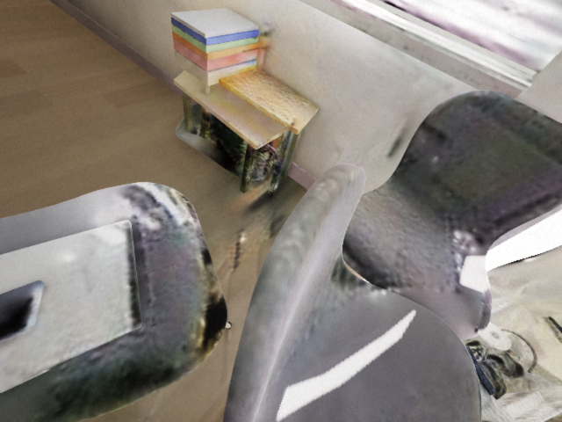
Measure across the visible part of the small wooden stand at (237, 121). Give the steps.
Actual size ~ 67.2 cm
Edges: (174, 81), (293, 157)
Size in the image = sqrt((293 - 174)**2 + (157 - 81)**2) = 141 px
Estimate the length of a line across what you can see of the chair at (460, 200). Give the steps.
Actual size ~ 58.6 cm
Edges: (403, 296), (520, 102)
Size in the image = sqrt((520 - 403)**2 + (296 - 102)**2) = 227 px
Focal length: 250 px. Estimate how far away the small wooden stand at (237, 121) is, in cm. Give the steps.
Distance = focal length * actual size / size in the image = 250 * 67.2 / 141 = 119.1 cm
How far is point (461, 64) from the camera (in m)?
0.754
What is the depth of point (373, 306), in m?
0.599
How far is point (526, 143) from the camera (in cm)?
67.1
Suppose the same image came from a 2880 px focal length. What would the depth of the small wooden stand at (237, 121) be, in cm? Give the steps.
Distance = focal length * actual size / size in the image = 2880 * 67.2 / 141 = 1372.6 cm
